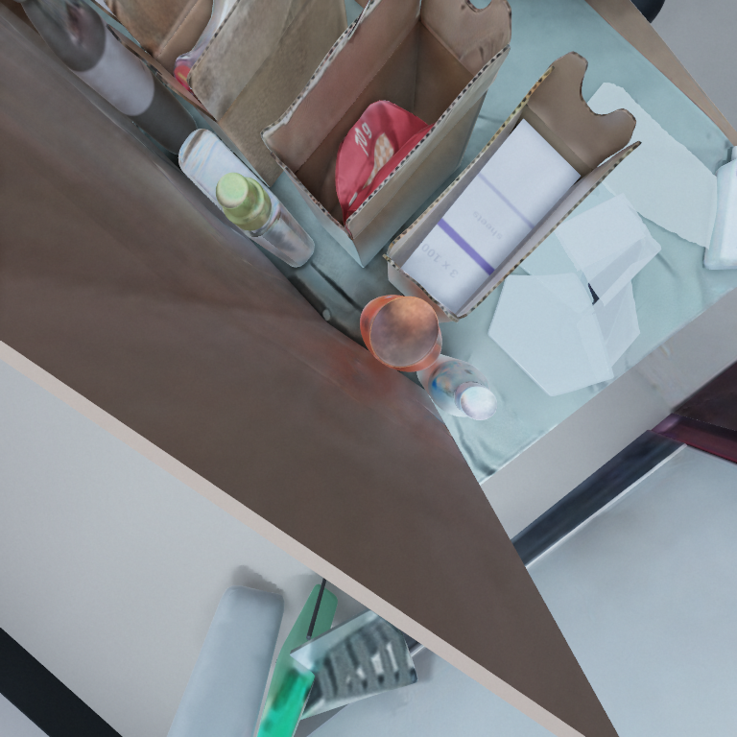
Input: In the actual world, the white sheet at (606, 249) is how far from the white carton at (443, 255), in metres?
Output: Roughly 0.262 metres.
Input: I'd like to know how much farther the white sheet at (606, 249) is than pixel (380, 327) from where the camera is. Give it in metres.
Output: Roughly 0.218 metres.
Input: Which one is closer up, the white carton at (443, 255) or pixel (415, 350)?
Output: Pixel (415, 350).
